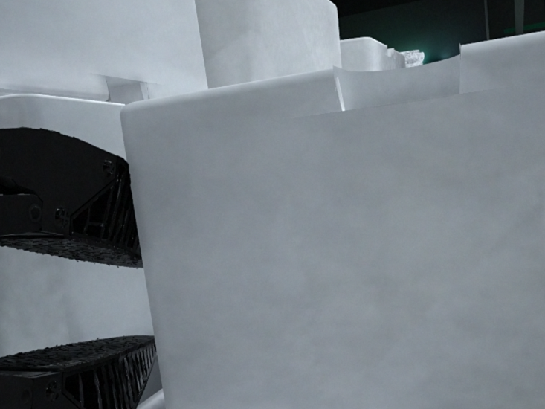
**side-to-side offset of point (x=115, y=96) from fingertips**
Left: 5.3 cm.

**How should the TCP move, along its own three axes, to reach point (x=104, y=100)?**
Left: 4.2 cm / up: 8.9 cm / forward: 3.9 cm.

**By how much should the gripper move forward to bring its tips level with point (x=115, y=96)?**
6.7 cm.

